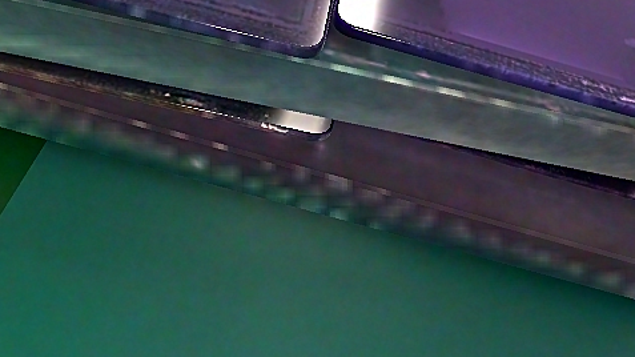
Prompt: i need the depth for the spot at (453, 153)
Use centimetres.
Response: approximately 25.1 cm

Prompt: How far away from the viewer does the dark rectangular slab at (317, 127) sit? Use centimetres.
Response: approximately 23.6 cm

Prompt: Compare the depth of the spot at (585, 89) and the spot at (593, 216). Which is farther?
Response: the spot at (593, 216)

